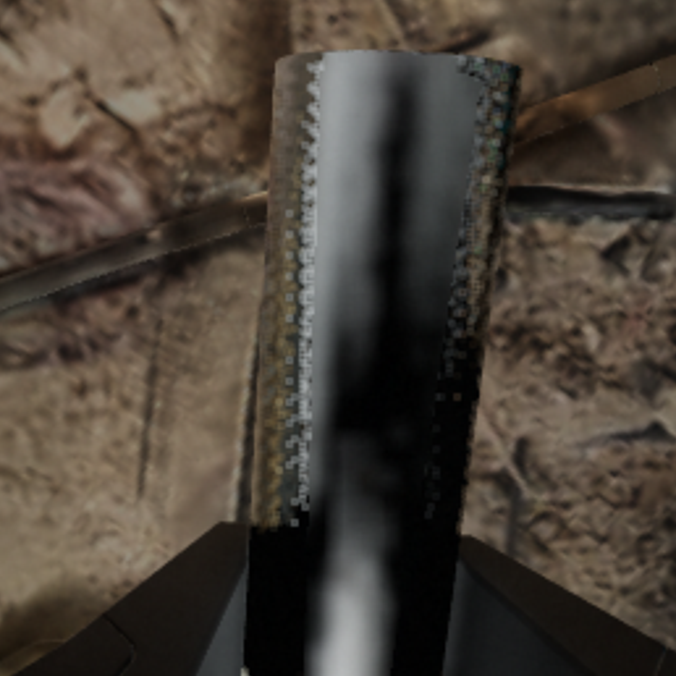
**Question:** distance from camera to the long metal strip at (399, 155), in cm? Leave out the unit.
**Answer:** 7.5

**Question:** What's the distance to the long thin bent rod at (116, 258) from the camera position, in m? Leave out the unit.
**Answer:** 0.216

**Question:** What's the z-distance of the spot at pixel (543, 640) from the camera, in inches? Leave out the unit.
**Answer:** 2.9

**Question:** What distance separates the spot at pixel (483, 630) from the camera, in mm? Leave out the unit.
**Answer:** 86

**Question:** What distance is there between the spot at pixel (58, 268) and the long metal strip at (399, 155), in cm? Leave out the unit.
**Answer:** 16.1

